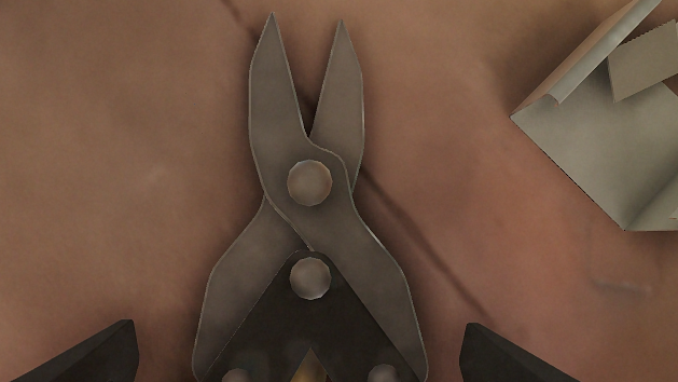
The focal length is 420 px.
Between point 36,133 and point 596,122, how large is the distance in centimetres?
16.8

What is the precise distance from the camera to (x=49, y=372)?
72 mm

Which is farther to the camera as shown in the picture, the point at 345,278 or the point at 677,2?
the point at 677,2

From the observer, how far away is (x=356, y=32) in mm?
131

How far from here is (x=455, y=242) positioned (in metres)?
0.13

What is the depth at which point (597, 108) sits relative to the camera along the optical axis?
0.444 feet

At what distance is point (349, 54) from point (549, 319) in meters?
0.10

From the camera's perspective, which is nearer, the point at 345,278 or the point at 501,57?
the point at 345,278

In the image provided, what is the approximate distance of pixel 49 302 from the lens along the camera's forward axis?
11.2cm

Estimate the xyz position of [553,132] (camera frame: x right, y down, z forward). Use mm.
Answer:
(65, -18, 133)

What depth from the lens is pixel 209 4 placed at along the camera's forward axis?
0.13 m

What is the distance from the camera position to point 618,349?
12.8cm

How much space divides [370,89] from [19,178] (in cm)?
10.6

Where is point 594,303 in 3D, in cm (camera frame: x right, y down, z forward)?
(7.5, 3.3, 12.9)

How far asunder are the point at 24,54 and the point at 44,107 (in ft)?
0.06

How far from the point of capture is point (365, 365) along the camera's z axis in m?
0.11

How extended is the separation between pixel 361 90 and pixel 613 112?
0.08 meters

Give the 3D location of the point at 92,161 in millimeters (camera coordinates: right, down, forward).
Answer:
(-72, -9, 118)

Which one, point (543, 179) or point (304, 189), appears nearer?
point (304, 189)

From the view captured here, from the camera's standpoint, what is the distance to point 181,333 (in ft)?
0.38

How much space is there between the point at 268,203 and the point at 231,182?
0.56 inches
